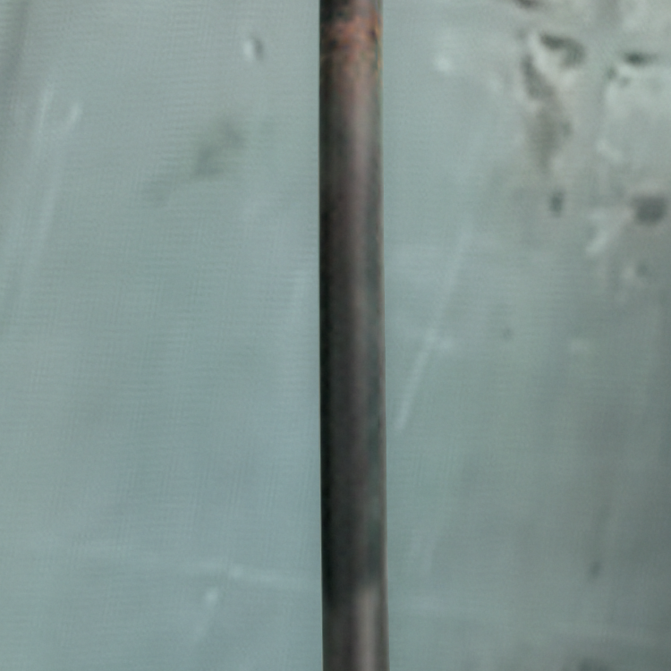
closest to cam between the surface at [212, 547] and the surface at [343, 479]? The surface at [343, 479].
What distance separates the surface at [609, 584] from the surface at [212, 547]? 67 millimetres.
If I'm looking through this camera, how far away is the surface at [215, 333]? 155 millimetres.
